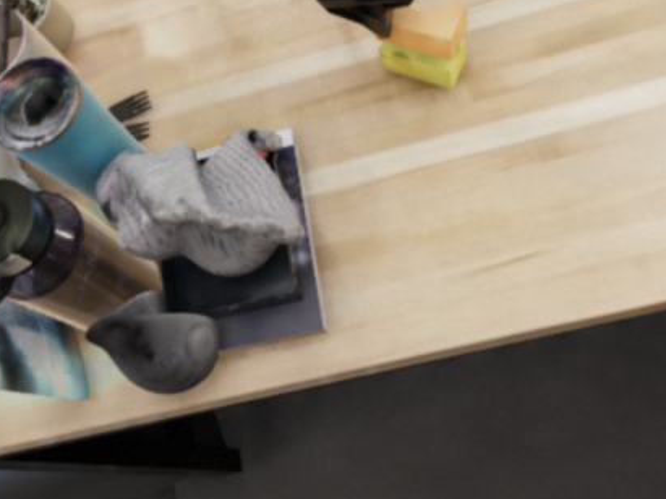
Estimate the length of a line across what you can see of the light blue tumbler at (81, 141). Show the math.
Physical span ≈ 7.7 cm
Edge pixels: (54, 178), (106, 110)
Span in pixels = sqrt((106 - 54)^2 + (178 - 110)^2) = 86 px
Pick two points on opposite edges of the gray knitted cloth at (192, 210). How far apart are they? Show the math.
Physical span ≈ 15.5 cm
Edge pixels: (117, 225), (289, 193)
Span in pixels = sqrt((289 - 117)^2 + (225 - 193)^2) = 175 px
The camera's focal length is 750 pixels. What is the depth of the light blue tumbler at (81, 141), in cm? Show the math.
Depth = focal length * physical span / span in pixels = 750 * 7.7 / 86 = 67.2 cm
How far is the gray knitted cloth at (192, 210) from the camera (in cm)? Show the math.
Depth = focal length * physical span / span in pixels = 750 * 15.5 / 175 = 66.4 cm
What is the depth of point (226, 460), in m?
1.552
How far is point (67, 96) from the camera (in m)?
0.636
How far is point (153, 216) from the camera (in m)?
0.641
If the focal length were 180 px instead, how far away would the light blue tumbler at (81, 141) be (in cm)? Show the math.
Depth = focal length * physical span / span in pixels = 180 * 7.7 / 86 = 16.1 cm
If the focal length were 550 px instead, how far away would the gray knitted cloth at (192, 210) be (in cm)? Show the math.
Depth = focal length * physical span / span in pixels = 550 * 15.5 / 175 = 48.7 cm
